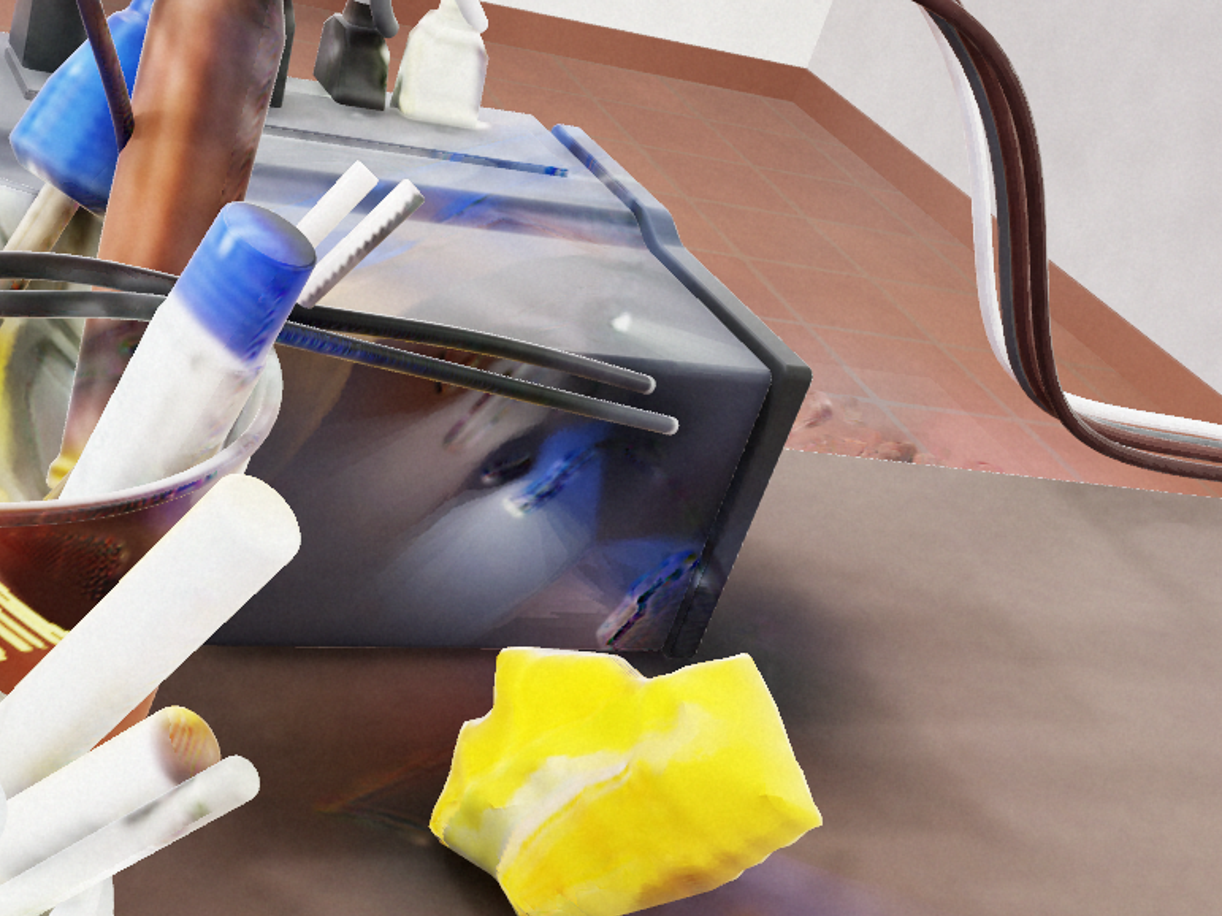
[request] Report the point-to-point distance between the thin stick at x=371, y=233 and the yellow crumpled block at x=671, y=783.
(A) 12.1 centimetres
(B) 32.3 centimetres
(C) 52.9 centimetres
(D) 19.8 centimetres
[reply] (A)
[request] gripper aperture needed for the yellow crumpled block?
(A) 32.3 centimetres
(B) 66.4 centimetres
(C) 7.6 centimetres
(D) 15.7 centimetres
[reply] (C)
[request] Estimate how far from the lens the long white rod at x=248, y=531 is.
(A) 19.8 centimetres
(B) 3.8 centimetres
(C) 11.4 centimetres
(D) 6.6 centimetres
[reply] (A)
